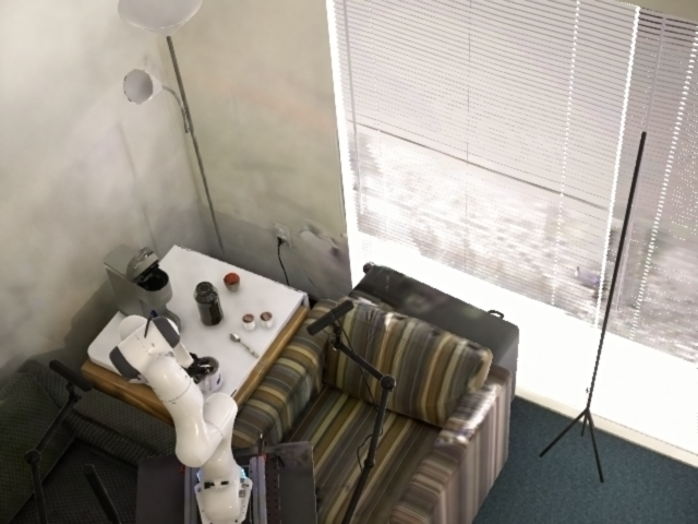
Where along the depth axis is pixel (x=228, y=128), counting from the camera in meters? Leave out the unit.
4.81
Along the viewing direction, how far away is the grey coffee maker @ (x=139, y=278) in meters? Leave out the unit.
4.38
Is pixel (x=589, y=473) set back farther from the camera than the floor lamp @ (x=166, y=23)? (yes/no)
Yes
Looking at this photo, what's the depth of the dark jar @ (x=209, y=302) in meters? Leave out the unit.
4.45
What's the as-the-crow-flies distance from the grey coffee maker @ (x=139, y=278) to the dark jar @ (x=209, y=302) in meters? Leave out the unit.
0.27
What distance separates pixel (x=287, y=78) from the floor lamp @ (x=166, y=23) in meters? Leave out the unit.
0.54
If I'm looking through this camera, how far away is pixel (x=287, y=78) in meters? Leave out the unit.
4.42
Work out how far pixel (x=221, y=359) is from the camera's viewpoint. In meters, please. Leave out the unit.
4.45
